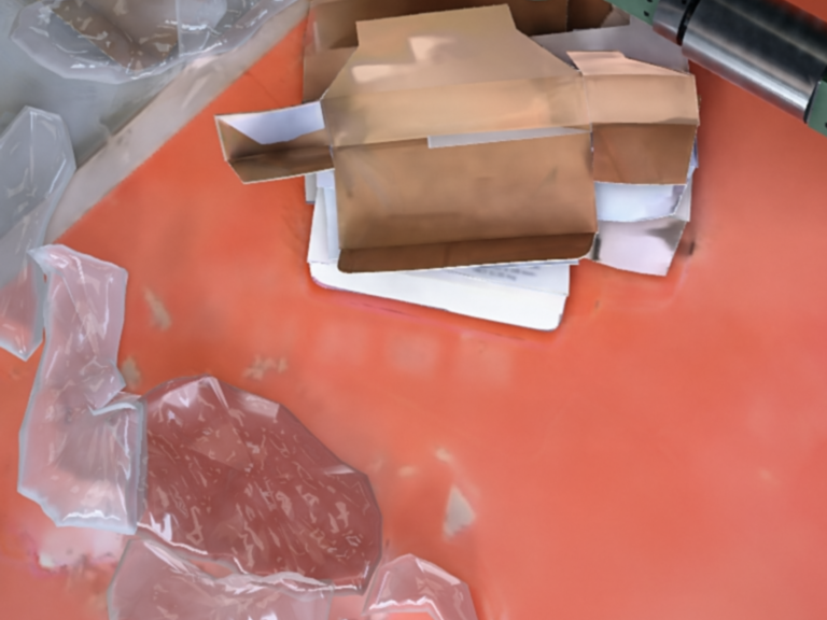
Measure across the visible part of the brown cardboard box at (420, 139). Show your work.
Actual span: about 38.6 cm
Edge pixels: (223, 154), (699, 120)
Span in pixels = sqrt((699 - 223)^2 + (154 - 120)^2) = 477 px
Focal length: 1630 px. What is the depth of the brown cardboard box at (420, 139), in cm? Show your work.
Distance = focal length * actual span / span in pixels = 1630 * 38.6 / 477 = 131.9 cm
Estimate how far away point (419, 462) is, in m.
1.373
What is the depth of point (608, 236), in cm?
131.2
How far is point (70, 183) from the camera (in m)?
1.428
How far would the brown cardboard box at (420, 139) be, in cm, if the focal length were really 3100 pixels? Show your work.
Distance = focal length * actual span / span in pixels = 3100 * 38.6 / 477 = 250.9 cm
